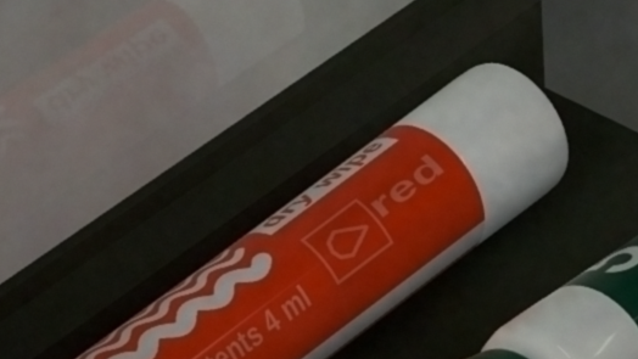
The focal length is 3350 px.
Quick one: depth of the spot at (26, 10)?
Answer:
About 37.3 cm
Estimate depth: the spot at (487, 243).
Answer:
About 41.5 cm
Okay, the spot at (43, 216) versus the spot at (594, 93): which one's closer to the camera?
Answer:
The spot at (43, 216)
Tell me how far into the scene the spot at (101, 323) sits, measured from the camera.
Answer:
About 39.0 cm
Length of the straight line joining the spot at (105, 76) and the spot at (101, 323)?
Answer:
About 2.9 cm
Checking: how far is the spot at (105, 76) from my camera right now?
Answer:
About 38.8 cm
